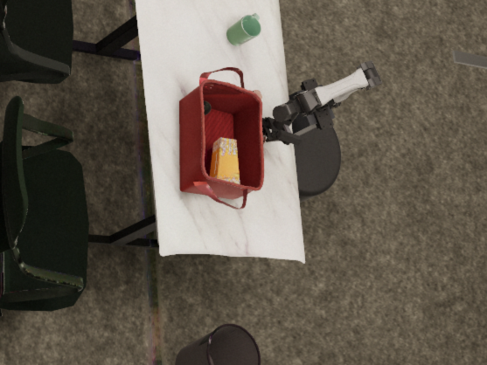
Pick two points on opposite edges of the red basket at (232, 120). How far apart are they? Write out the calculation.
Physical span ≈ 29.3 cm
Edge pixels: (179, 138), (262, 138)
Span in the image = 262 − 179 = 83 px
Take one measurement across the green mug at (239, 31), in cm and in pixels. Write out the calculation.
Physical span ≈ 13.1 cm
Edge pixels: (227, 38), (258, 21)
Span in the image = √((258 − 227)² + (38 − 21)²) = 35 px
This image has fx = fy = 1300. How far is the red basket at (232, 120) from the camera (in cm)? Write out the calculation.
Depth = focal length × physical span ÷ span in the image = 1300 × 29.3 ÷ 83 = 458.9 cm
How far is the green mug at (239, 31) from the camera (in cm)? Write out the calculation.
Depth = focal length × physical span ÷ span in the image = 1300 × 13.1 ÷ 35 = 486.6 cm
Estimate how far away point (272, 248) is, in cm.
466.8
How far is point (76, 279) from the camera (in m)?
4.277
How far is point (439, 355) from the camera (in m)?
5.975
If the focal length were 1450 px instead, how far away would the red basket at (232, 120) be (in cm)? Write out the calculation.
Depth = focal length × physical span ÷ span in the image = 1450 × 29.3 ÷ 83 = 511.9 cm
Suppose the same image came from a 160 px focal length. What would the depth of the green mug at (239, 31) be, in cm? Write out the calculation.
Depth = focal length × physical span ÷ span in the image = 160 × 13.1 ÷ 35 = 59.9 cm
